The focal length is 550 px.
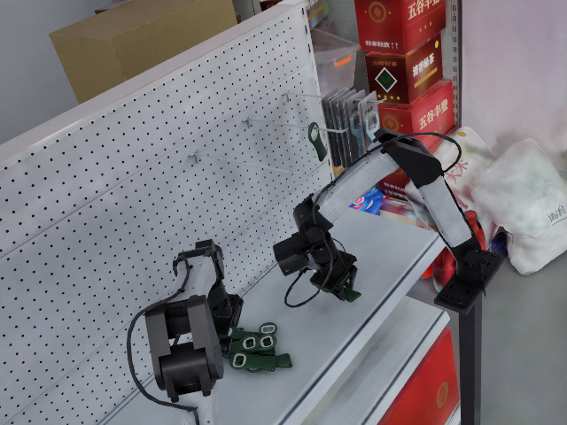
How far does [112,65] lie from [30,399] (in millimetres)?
977

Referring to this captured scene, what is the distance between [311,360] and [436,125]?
1848mm

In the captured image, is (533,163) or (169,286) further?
(533,163)

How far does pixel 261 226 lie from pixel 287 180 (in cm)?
14.6

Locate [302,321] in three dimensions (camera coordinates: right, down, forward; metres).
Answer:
(0.046, 0.265, 1.324)

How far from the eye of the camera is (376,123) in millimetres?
1279

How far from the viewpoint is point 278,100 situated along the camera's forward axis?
138.4 centimetres

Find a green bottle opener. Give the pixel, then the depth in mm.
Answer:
(240, 343), 1266 mm

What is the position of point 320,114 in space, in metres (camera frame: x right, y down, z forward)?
(0.102, -0.273, 1.524)

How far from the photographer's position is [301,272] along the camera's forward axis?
4.200ft

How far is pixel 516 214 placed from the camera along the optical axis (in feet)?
8.068

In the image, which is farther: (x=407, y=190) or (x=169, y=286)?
(x=407, y=190)

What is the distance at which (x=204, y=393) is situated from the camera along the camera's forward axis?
31.03 inches

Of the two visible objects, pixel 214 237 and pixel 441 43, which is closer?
pixel 214 237

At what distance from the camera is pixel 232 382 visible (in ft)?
3.980

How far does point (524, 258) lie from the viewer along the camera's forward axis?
2.496 metres

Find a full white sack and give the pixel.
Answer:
(529, 189)

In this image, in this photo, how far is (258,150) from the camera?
1.374 meters

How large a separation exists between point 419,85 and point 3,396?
2156 millimetres
